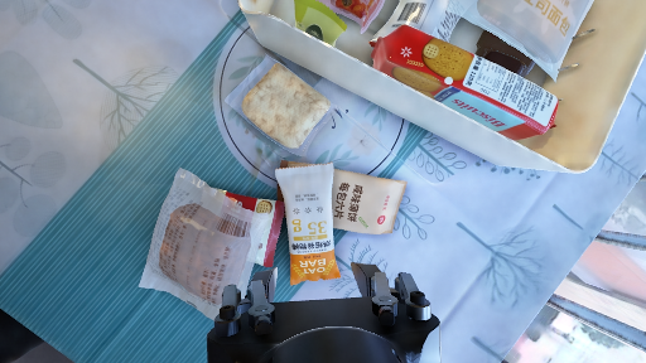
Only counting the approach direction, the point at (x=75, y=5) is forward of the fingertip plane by 6.5 cm.
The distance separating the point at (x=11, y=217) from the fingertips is 30.0 cm.
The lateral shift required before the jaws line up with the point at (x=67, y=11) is 24.0 cm to the left.
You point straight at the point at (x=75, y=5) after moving 23.3 cm to the left and 24.3 cm up.
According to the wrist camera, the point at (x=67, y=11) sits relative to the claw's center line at 23.7 cm up.
